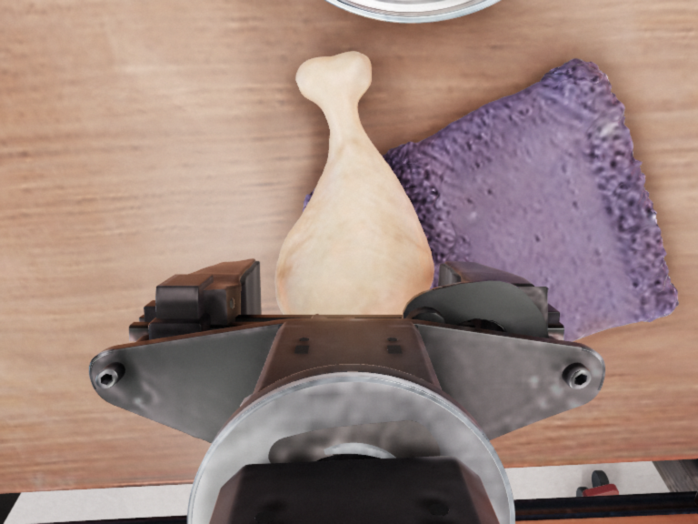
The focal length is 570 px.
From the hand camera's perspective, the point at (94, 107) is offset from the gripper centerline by 2.3 inches up.
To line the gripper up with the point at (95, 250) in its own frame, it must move 0.3 inches up.
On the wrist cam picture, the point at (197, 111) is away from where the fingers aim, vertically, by 2.2 inches up.
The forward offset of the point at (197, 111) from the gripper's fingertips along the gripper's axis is 0.9 inches.
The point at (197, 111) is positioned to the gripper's left.
